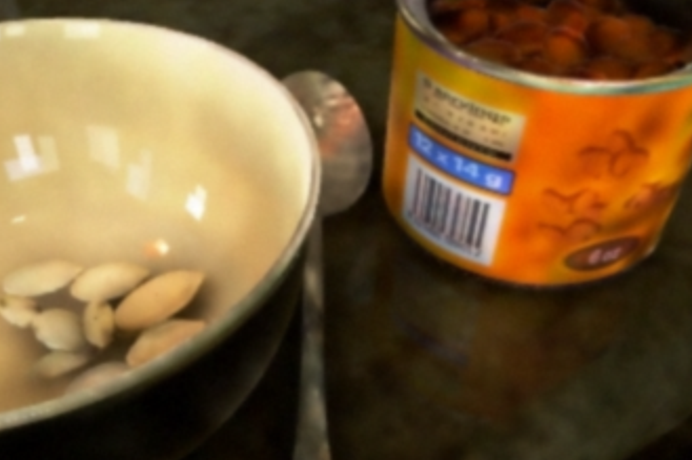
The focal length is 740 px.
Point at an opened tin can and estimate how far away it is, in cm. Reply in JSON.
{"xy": [470, 148], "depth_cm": 17.8}
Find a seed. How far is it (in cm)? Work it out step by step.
Position in the image: (120, 274)
Endpoints: (71, 289), (149, 273)
Span in pixels = √((149 − 71)² + (289 − 273)²) = 80 px
Actual span ≈ 1.9 cm
Depth = focal length × actual span / span in pixels = 740 × 1.9 / 80 = 17.6 cm
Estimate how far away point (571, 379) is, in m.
0.181
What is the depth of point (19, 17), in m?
0.313
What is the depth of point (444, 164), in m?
0.186
